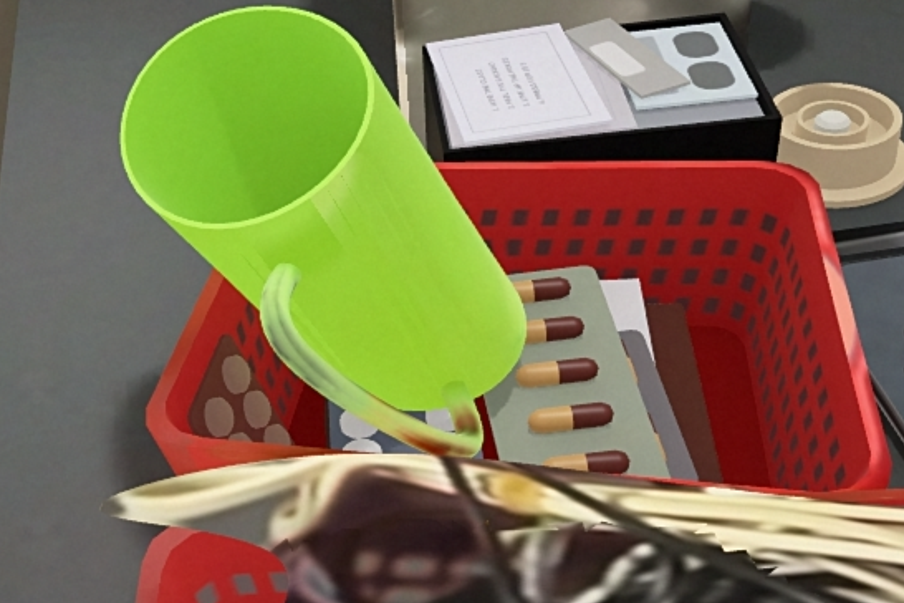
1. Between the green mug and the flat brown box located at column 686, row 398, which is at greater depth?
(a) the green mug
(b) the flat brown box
(b) the flat brown box
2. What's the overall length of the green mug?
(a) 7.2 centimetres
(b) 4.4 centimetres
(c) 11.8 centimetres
(c) 11.8 centimetres
